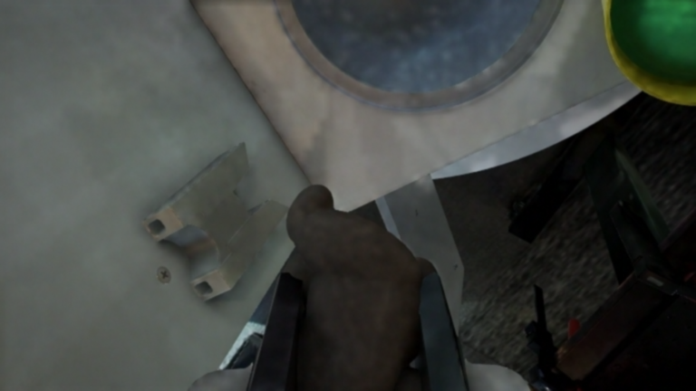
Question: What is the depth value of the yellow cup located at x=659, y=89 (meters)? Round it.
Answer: 0.23 meters

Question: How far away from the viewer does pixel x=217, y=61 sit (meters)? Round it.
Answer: 0.34 meters

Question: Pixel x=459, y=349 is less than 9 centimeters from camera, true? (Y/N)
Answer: N

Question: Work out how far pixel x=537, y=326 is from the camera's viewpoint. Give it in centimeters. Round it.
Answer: 85 centimeters

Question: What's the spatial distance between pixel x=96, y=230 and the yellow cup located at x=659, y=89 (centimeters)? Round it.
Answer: 23 centimeters

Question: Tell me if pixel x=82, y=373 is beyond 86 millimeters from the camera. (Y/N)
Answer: Y

